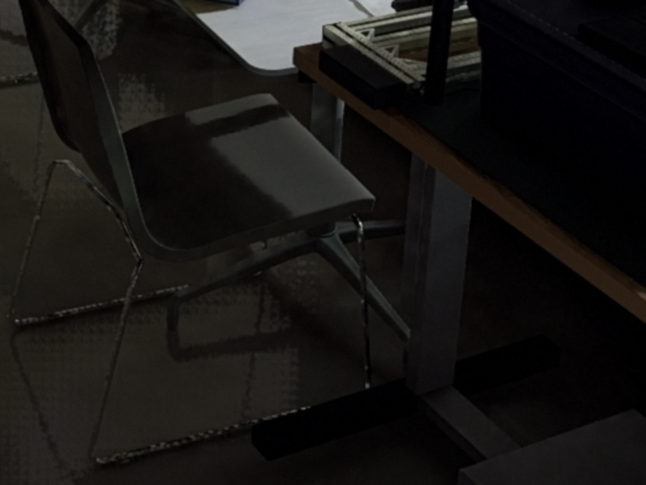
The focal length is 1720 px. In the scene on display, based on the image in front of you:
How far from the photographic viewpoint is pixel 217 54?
4.82 meters

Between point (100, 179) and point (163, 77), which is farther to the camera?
point (163, 77)

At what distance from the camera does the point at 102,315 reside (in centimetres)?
366.8

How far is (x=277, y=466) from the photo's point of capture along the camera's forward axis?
3263 millimetres

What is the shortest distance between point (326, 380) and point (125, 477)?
0.50 m

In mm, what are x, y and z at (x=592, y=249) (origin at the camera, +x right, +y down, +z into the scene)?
(370, 10, 2360)

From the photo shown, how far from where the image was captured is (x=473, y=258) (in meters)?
3.95

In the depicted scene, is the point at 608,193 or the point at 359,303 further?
the point at 359,303

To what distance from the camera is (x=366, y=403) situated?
333.5cm

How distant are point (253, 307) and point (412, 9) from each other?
0.95 metres

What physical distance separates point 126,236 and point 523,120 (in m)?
0.90

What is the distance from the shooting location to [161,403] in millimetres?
3412

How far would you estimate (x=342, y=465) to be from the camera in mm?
3276

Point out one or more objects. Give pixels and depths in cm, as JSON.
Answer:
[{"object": "storage tub", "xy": [585, 139], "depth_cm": 247.5}]

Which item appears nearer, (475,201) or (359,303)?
(359,303)

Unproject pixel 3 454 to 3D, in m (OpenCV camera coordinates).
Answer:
(-0.602, 0.398, 3.251)

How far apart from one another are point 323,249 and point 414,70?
982mm

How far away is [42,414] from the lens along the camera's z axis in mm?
3362
